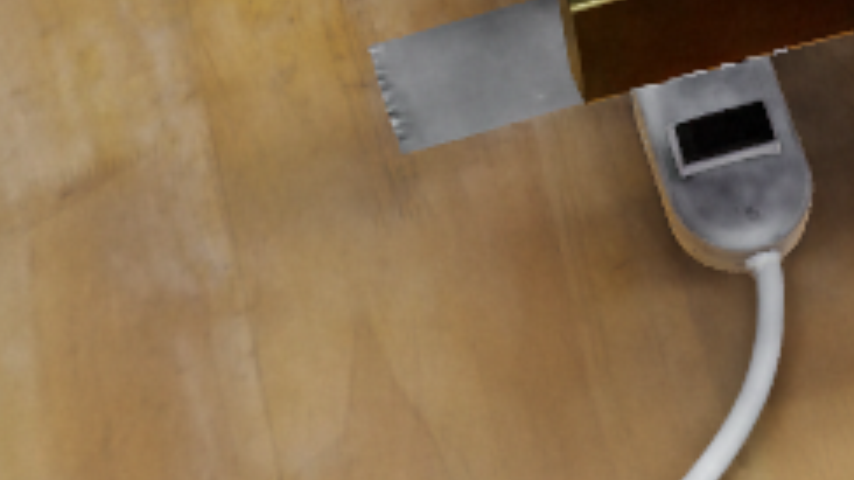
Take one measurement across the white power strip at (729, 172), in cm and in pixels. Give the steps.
Actual size ≈ 5.1 cm
Edge pixels: (661, 196), (800, 149)
Size in pixels = √((800 − 661)² + (196 − 149)²) = 147 px
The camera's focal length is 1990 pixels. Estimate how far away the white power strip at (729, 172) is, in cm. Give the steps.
Depth = focal length × actual size / size in pixels = 1990 × 5.1 / 147 = 69.0 cm
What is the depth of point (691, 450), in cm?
67.6
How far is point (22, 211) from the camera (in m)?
0.738
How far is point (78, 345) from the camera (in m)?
0.713
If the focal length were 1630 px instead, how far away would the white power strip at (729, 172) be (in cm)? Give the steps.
Depth = focal length × actual size / size in pixels = 1630 × 5.1 / 147 = 56.6 cm
